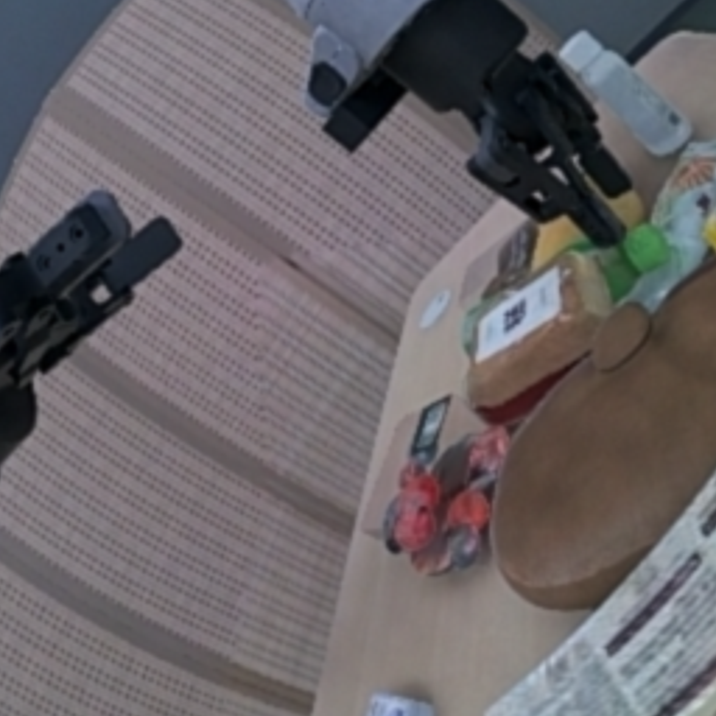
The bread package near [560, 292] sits 274 mm from the camera.
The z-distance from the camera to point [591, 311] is 250 mm.
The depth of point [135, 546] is 1034 mm.
